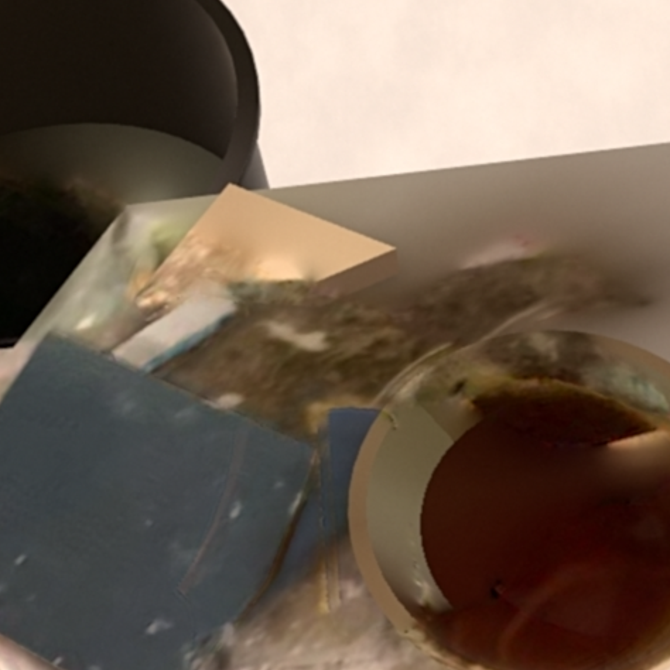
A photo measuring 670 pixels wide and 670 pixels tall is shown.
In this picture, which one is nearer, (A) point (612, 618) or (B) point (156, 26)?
(A) point (612, 618)

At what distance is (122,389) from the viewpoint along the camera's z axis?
55.6cm

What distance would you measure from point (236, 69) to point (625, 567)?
0.530 metres

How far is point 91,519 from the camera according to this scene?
0.512m

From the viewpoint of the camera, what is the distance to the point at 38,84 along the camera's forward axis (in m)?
1.098

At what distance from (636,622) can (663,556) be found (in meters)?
0.034

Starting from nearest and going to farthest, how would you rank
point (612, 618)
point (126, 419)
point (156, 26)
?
1. point (612, 618)
2. point (126, 419)
3. point (156, 26)

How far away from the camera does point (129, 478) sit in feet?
1.716

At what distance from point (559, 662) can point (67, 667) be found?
214 millimetres

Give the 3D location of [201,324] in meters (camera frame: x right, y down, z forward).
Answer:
(-0.068, -0.004, 0.568)

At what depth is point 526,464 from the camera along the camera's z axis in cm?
48.5

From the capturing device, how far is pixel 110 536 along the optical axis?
505mm

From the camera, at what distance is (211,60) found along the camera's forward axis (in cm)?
94.5

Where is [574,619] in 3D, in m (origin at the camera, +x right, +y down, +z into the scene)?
(0.102, 0.122, 0.436)

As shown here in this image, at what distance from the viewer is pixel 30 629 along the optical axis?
0.483m

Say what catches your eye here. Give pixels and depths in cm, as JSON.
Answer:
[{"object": "dark blue square", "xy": [47, 533], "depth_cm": 51.1}, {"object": "small white strip", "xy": [184, 342], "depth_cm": 56.2}, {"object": "brown round container", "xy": [571, 560], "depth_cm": 45.2}, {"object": "wooden block", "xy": [218, 249], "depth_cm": 58.4}]

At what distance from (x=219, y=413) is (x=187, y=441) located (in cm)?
2.1
